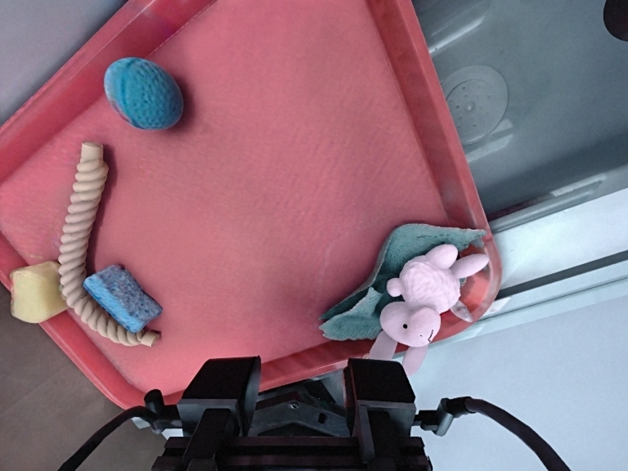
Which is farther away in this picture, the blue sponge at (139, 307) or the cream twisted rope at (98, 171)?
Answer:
blue sponge
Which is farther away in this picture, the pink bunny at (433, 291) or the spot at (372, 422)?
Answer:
pink bunny at (433, 291)
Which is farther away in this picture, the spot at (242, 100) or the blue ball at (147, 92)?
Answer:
spot at (242, 100)
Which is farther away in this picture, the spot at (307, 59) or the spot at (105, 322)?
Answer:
spot at (105, 322)
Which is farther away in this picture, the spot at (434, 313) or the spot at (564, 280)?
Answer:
spot at (564, 280)
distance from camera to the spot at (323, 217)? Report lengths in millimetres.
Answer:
180
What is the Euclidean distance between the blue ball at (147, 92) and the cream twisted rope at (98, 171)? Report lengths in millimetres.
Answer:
88
